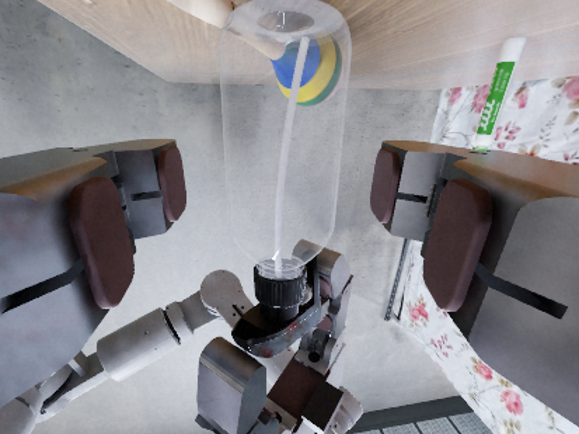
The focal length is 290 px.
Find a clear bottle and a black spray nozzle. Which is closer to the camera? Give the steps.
Clear bottle: pixel (276, 80), depth ≈ 11.1 cm
Black spray nozzle: pixel (278, 320), depth ≈ 17.3 cm
Comparison: 11.1 < 17.3
Closer to the camera: clear bottle
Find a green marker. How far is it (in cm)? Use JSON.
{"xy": [503, 82], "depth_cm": 27.6}
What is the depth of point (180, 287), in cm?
102.0
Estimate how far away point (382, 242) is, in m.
1.098
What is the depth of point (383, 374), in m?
1.459
